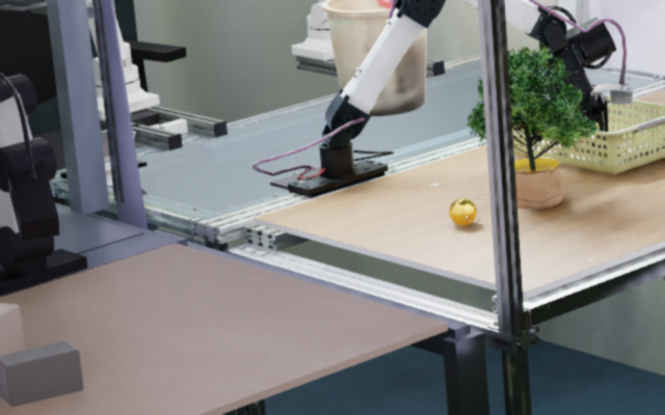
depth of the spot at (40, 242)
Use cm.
395 centimetres

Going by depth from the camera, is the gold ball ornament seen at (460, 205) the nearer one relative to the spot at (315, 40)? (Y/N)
Y

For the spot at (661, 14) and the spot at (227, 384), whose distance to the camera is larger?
The spot at (661, 14)

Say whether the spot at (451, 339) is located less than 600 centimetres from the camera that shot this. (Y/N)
Y

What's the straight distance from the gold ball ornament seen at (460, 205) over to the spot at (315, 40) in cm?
134 centimetres

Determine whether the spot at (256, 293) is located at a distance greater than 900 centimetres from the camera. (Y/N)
N

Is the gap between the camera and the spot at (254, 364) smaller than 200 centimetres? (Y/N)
N

